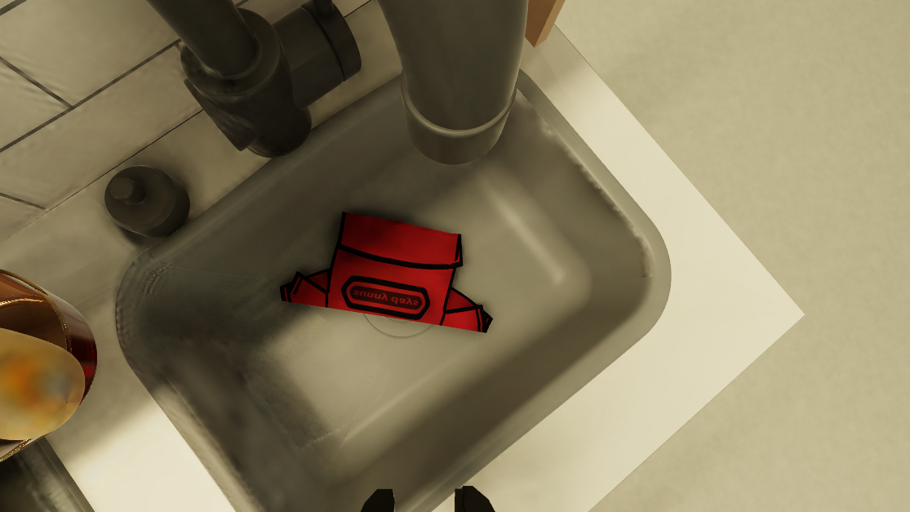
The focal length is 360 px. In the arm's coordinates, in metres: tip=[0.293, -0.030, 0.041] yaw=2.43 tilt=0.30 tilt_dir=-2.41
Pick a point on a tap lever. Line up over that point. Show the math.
Tap lever: pixel (326, 9)
Going straight down, the gripper lands at: (419, 468)
Gap right in the picture ≈ -0.040 m
Gap up in the picture ≈ 0.197 m
Picture right, in the arm's axes = (cos(yaw), sin(yaw)) = (cos(2.43), sin(2.43)) = (-0.757, 0.653)
Picture up, in the arm's axes = (-sin(yaw), cos(yaw)) = (-0.653, -0.757)
Move = gap right · picture right + gap up · picture up = -0.040 · (-0.757, 0.653) + 0.197 · (-0.653, -0.757) = (-0.098, -0.175) m
New position = tip + move = (0.293, -0.030) + (-0.098, -0.175) = (0.195, -0.205) m
Distance to move = √((-0.098)² + (-0.175)²) = 0.201 m
Lined up already (within 0.02 m)? 0.201 ≥ 0.02, so no
